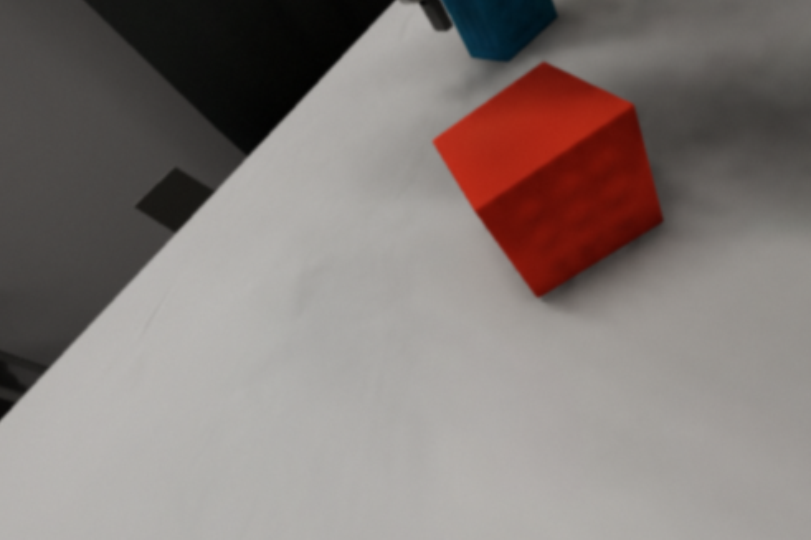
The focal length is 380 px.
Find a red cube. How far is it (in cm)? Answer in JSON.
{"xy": [577, 172], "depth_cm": 11.4}
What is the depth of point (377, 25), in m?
0.63
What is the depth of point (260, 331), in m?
0.23
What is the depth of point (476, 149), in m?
0.13
